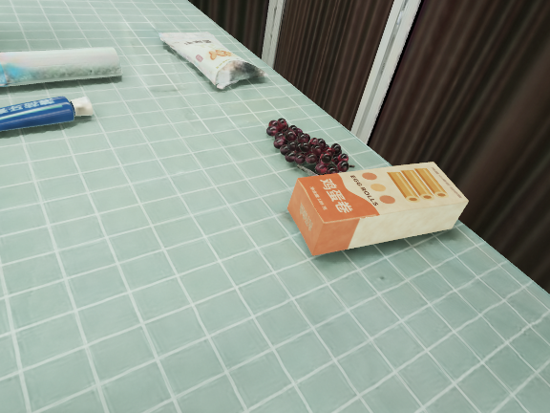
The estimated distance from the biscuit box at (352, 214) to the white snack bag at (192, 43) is 53 centimetres.
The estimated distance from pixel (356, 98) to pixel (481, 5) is 32 centimetres.
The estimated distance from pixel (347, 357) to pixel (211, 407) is 13 centimetres.
